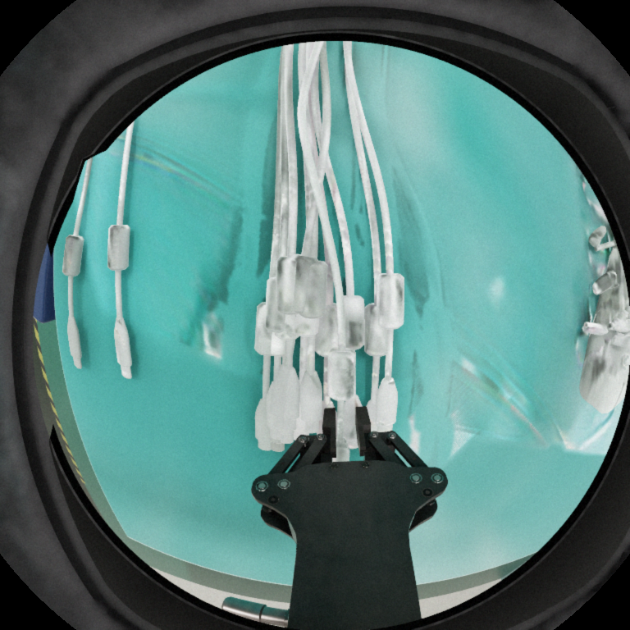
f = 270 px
**Question:** Which is further into the scene, the surface at x=303, y=100 or the surface at x=47, y=309?
**Answer:** the surface at x=47, y=309

**Question:** Which is further into the scene, the surface at x=615, y=346 or the surface at x=120, y=234?
**Answer:** the surface at x=615, y=346

**Question:** At what distance from the camera does the surface at x=337, y=313 appear in millimetres?
**Answer:** 157 millimetres

**Question:** Report the depth value at the surface at x=301, y=395. (in millimetres)
**Answer:** 175 millimetres

**Question:** If I drew a straight line from the surface at x=47, y=309 to the surface at x=120, y=234, how long would it be in millimetres?
**Answer:** 681 millimetres

**Question:** Give the depth of the surface at x=349, y=237 relative to the camera. (in millimetres)
**Answer:** 157 millimetres

